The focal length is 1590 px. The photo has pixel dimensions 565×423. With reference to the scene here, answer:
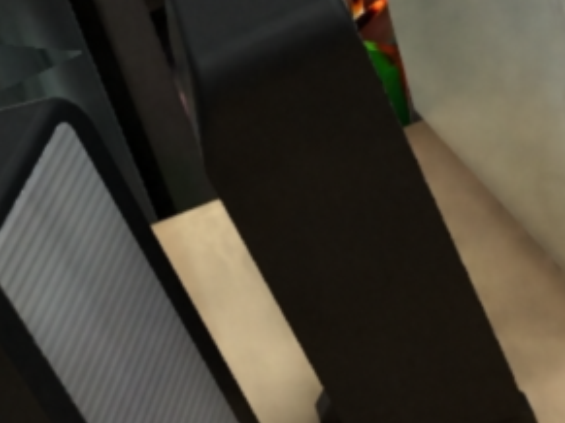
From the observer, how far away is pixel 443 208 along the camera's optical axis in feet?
1.822

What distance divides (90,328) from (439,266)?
92mm

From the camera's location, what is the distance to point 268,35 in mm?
344

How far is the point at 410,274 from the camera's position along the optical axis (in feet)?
1.251

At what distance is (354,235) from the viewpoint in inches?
14.65

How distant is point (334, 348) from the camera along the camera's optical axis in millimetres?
389

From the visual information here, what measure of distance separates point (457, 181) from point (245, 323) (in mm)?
94

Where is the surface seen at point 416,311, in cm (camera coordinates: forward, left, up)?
(38.8, -3.3, -2.4)

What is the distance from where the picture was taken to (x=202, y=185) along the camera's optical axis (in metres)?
0.928

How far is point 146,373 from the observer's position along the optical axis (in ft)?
1.158

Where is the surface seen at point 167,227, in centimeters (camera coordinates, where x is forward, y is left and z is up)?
(59.2, 4.3, -0.6)

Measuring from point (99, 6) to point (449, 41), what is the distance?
36.3cm

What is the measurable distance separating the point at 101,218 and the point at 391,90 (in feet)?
2.212

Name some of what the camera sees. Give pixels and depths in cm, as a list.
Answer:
- dark speaker (0, 371): 30.9 cm

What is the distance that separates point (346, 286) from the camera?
0.380m
